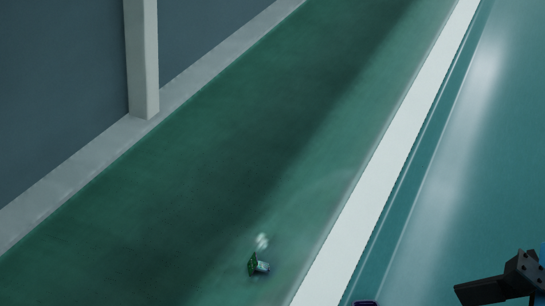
<question>Could you estimate how far the white rail near 408,122 is from the camera?</question>
<answer>The depth of the white rail near 408,122 is 105.5cm.</answer>
<question>How much farther from the camera is the point at 392,66 than the board near 263,265?</question>
<answer>The front-to-back separation from the board near 263,265 back to the point at 392,66 is 50.7cm.</answer>
<question>What's the camera's distance to the point at 217,147?</question>
<answer>The estimated depth of the point at 217,147 from the camera is 96.1cm.</answer>
<question>Which is nearer to us in this shot, the point at 414,72 or the point at 450,130?</question>
<answer>Comparing the point at 414,72 with the point at 450,130, the nearer to the camera is the point at 450,130.</answer>
<question>Does the gap between the lens and the point at 347,70 exceed 220cm? Write 1 for yes and 0 for no.</question>
<answer>0</answer>
<question>The point at 493,150: less than 200cm from camera? Write 1 for yes and 0 for no.</question>
<answer>1</answer>
